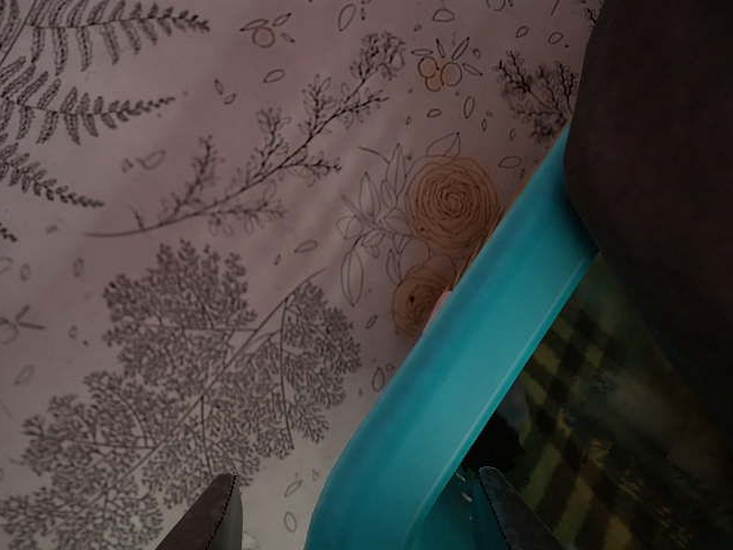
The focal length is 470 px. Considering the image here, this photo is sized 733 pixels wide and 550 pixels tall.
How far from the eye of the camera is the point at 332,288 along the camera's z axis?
173mm

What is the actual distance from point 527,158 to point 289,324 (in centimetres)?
11.6

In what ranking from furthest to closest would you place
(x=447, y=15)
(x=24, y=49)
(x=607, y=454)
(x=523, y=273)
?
1. (x=447, y=15)
2. (x=24, y=49)
3. (x=607, y=454)
4. (x=523, y=273)

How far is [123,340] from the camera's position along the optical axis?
15.7cm

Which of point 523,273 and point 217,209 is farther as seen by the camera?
point 217,209

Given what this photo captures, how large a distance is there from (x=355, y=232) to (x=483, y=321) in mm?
107

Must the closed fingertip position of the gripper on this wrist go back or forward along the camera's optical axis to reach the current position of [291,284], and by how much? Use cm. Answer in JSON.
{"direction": "forward", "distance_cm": 7.3}

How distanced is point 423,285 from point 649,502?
9.8 centimetres

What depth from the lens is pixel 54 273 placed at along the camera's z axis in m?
0.153

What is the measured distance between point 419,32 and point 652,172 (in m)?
0.150

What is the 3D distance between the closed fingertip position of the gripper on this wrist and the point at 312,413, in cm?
7.7

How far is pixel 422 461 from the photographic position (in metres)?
0.071

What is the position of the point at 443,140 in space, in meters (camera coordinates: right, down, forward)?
(0.030, -0.053, 0.182)

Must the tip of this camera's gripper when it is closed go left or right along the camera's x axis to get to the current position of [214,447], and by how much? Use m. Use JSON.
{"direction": "left", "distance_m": 0.052}

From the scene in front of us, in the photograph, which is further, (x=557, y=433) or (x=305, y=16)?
(x=305, y=16)

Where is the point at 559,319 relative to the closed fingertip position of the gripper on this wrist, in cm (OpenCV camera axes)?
(5.4, -3.3, 2.9)

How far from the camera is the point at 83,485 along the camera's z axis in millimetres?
155

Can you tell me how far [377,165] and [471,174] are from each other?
38mm

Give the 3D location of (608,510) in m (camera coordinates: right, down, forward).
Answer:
(0.056, 0.054, 0.107)

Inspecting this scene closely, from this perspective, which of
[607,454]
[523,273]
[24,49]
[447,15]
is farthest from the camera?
[447,15]

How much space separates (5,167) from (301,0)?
0.378ft

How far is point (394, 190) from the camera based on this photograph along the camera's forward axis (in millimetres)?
178

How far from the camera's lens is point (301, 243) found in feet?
0.558

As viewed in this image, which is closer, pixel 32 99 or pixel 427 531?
pixel 427 531

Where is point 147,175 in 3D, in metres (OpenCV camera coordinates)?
(-0.075, -0.034, 0.159)

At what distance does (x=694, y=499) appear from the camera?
10.1 centimetres

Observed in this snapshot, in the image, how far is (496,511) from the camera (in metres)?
0.081
